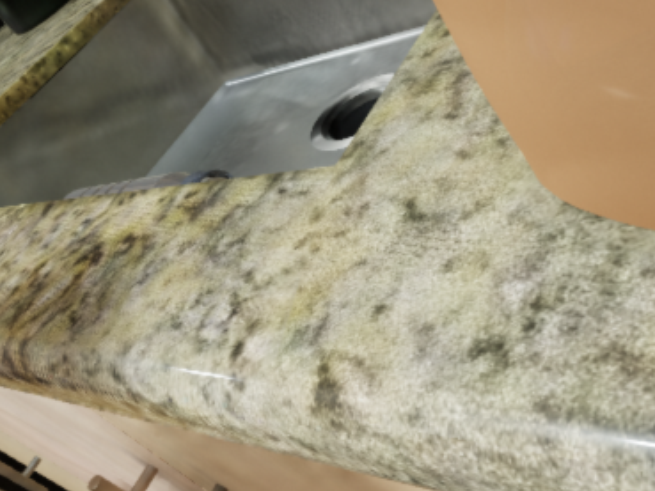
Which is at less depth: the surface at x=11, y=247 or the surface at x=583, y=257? The surface at x=583, y=257.
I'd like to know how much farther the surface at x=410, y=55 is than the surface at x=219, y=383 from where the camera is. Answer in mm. Approximately 75 millimeters.
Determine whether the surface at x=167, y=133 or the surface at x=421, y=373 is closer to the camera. The surface at x=421, y=373.
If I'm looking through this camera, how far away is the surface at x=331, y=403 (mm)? Approximately 158 millimeters.
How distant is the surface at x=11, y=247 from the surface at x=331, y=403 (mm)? Approximately 252 millimeters.
